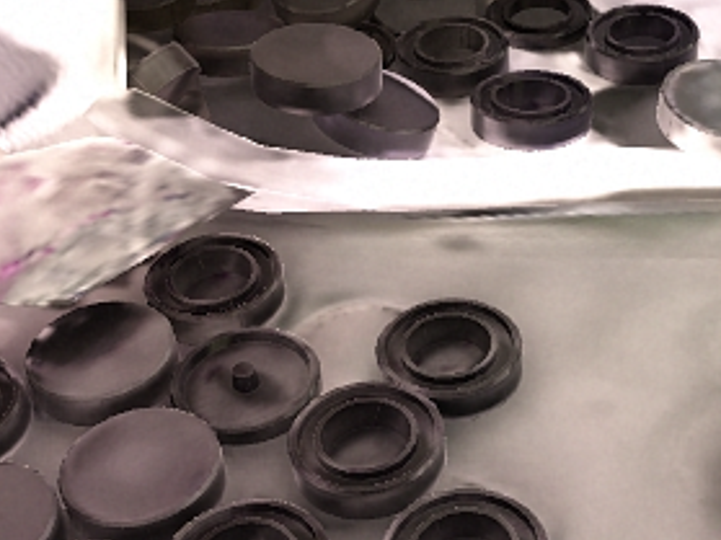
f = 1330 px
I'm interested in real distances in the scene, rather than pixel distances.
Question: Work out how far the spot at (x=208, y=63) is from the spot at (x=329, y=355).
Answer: approx. 120 mm

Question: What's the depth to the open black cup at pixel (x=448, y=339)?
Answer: approx. 316 mm

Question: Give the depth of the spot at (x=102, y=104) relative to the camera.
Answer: approx. 350 mm

